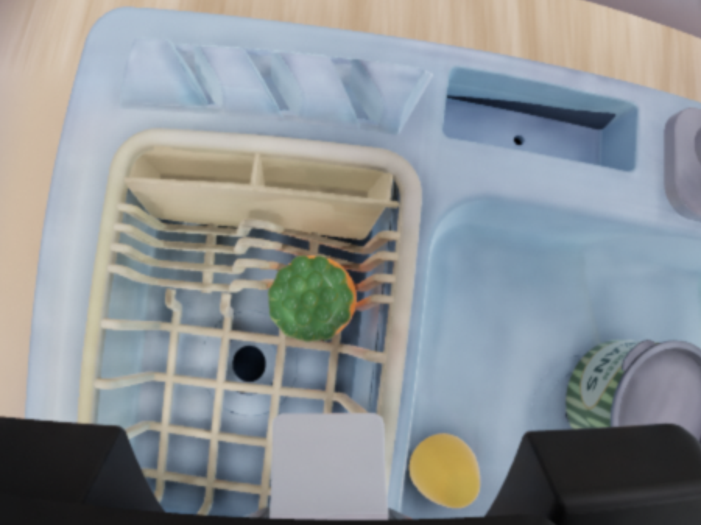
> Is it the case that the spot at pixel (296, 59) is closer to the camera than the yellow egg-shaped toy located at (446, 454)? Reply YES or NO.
YES.
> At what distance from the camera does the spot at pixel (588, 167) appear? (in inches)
Around 9.5 in.
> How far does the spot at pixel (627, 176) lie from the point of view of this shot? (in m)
About 0.243 m from the camera.
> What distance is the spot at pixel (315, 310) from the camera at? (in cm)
22.1 cm or so.
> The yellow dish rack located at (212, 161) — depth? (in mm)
That's 242 mm.
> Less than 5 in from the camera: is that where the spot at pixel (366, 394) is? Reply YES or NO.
NO.
